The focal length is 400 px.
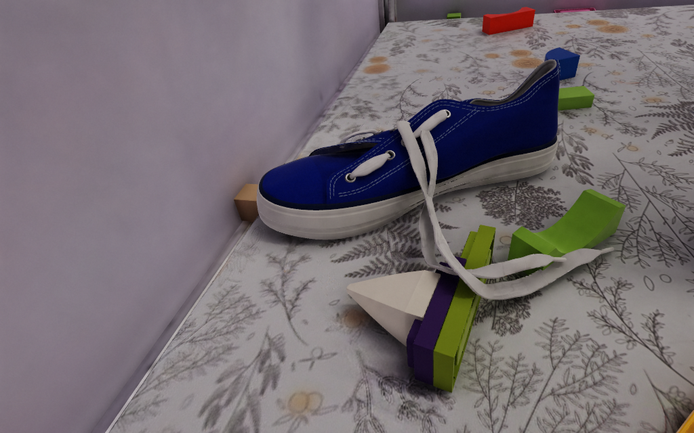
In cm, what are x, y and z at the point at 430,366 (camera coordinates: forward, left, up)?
(19.5, -4.1, -7.3)

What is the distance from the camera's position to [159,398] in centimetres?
21.9

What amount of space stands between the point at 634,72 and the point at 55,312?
1.950 ft

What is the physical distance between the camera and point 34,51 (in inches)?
7.23

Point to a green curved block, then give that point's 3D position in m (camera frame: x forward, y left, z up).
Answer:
[585,221], at (0.267, -0.158, -0.003)

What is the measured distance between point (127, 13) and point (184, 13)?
0.05 metres

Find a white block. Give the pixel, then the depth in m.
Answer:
[416, 295], 0.213 m

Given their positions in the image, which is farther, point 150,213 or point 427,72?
point 427,72

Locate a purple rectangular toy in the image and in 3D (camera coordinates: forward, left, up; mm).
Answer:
(423, 364), at (197, -37, -73)

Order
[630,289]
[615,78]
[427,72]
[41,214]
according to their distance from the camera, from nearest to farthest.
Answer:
[41,214] < [630,289] < [615,78] < [427,72]

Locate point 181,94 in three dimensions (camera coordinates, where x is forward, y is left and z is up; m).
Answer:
(0.276, 0.114, 0.084)

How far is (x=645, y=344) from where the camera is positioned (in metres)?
0.21

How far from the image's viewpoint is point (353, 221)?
29.4 centimetres

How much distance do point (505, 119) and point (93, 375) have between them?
0.32 m

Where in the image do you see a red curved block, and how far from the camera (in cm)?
[523, 17], 63.6 cm

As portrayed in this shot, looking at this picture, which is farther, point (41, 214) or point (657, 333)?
point (657, 333)

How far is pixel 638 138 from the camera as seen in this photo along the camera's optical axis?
36.2cm

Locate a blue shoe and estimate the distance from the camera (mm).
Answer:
(329, 200), 288 mm

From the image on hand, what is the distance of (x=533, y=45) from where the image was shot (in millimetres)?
581

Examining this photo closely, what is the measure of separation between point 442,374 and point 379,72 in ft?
1.54

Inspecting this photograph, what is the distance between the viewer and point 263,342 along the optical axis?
240 millimetres

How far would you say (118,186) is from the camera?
23.3 cm
